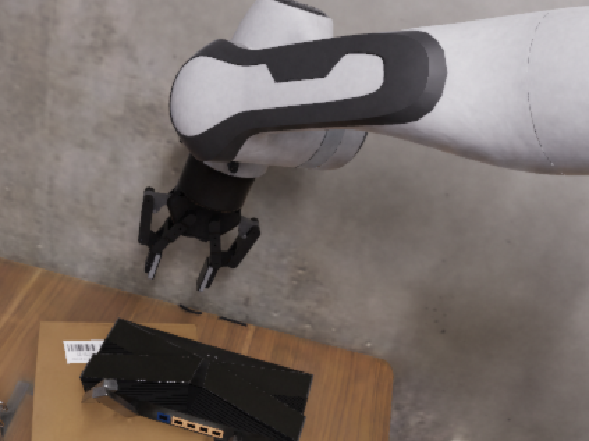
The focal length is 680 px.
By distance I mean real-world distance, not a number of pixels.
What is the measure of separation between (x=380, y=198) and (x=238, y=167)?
248 millimetres

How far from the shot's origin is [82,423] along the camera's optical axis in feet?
2.36

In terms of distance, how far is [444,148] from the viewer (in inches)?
17.10

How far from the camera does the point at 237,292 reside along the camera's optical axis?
3.185 feet

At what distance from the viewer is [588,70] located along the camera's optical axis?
34.5 cm

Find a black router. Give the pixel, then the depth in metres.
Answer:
[266,412], 0.745 metres

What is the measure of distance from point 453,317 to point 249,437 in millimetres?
358

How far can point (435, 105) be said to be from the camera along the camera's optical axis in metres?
0.40

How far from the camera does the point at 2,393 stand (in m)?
0.80

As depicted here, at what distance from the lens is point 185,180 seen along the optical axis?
2.292 feet

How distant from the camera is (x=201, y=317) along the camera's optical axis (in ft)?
3.24

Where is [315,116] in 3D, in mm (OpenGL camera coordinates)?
(13, 70, -450)

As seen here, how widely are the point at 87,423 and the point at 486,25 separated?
1.935 ft

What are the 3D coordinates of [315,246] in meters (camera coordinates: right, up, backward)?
(0.028, -0.035, -0.908)
